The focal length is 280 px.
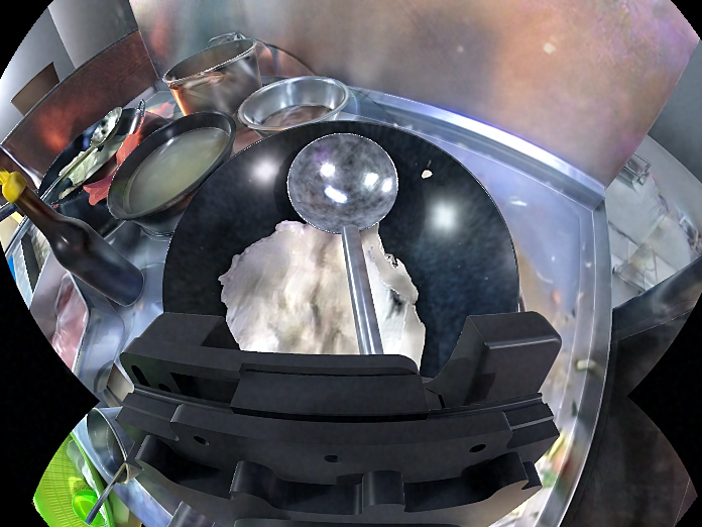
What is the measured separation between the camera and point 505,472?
2.9 centimetres

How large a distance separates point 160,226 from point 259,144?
23.4cm

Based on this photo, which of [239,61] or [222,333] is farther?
[239,61]

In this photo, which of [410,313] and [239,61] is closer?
[410,313]

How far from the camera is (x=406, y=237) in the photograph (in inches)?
13.64

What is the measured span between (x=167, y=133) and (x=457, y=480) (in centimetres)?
67.9

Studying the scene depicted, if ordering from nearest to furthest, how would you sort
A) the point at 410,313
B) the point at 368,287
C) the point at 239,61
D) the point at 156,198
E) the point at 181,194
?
the point at 368,287 < the point at 410,313 < the point at 181,194 < the point at 156,198 < the point at 239,61

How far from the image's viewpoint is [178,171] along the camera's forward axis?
0.423m

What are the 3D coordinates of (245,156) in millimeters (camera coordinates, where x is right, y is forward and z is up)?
(-132, 317, 133)

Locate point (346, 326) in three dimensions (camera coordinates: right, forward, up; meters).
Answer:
(-0.005, 0.295, -0.067)

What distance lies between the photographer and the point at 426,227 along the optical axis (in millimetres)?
336

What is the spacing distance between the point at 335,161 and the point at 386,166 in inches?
2.58

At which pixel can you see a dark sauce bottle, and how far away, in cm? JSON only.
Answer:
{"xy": [78, 254], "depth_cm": 24.6}

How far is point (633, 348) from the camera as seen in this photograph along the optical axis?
0.368 meters

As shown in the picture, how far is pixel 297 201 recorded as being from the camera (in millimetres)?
309

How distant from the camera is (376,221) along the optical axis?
0.302 meters

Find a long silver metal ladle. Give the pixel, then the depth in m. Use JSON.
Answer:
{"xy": [338, 192], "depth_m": 0.341}

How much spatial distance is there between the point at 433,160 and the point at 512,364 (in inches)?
12.48

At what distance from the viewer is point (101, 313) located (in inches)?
11.30
